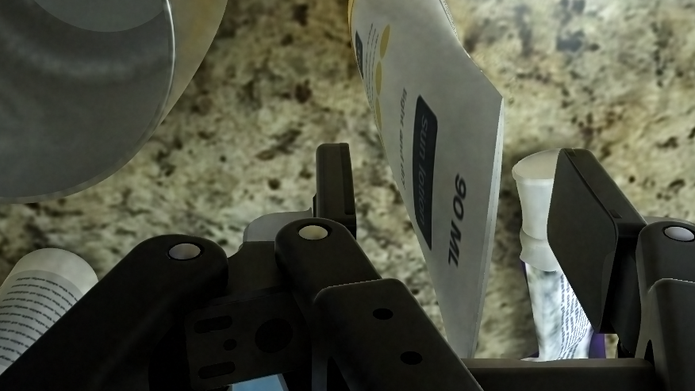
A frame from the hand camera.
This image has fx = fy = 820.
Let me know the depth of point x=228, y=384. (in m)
0.125m

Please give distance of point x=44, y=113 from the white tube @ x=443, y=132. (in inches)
5.1in

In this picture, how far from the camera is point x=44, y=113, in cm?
23.2cm

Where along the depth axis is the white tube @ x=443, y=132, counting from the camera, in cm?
15.1cm

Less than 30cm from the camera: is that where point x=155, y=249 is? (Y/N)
Y

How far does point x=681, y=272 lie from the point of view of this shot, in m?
0.117m

